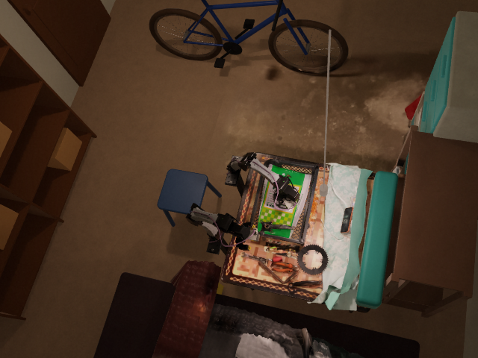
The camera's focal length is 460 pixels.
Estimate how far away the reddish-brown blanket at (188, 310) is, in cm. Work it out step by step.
Actual span ≈ 26.9 cm
Opposite edges: (169, 306), (209, 316)
Span in pixels = sqrt((209 - 169)^2 + (316 - 306)^2) = 41 px
Depth = focal length * actual span / span in pixels = 460 * 26.9 / 41 = 301.8 cm
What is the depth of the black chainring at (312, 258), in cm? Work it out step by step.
Actual span ≈ 17.5 cm
Opposite edges: (302, 269), (323, 249)
Span in pixels = sqrt((323 - 302)^2 + (269 - 249)^2) = 29 px
Depth = focal length * actual span / span in pixels = 460 * 17.5 / 29 = 277.6 cm
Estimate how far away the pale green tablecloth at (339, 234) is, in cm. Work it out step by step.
Actual span ≈ 91.1 cm
Opposite edges: (331, 309), (348, 164)
Span in pixels = sqrt((348 - 331)^2 + (309 - 164)^2) = 146 px
Depth = focal length * actual span / span in pixels = 460 * 91.1 / 146 = 287.0 cm
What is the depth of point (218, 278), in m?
2.922
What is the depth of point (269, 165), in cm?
294.3
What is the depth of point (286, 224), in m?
2.828
